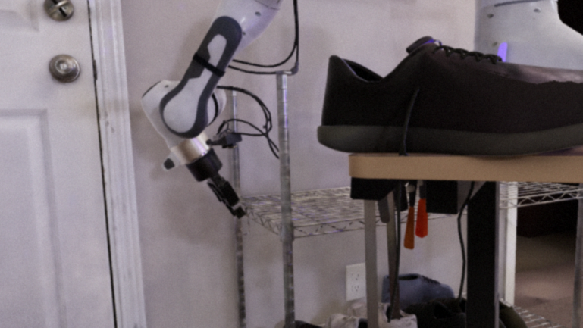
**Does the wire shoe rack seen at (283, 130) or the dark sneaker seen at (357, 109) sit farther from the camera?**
The wire shoe rack

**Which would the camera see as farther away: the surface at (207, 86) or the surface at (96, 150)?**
The surface at (96, 150)

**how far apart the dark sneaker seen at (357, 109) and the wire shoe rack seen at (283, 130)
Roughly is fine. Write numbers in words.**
Forty-six centimetres

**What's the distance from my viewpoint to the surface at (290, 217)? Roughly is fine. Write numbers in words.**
Ninety-four centimetres

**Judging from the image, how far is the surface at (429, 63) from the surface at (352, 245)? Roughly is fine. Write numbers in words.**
One hundred thirteen centimetres

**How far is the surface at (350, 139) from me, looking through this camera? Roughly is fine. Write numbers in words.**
Forty-eight centimetres

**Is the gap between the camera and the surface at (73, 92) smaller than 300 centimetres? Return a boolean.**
True

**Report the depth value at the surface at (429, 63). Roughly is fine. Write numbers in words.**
Forty-three centimetres

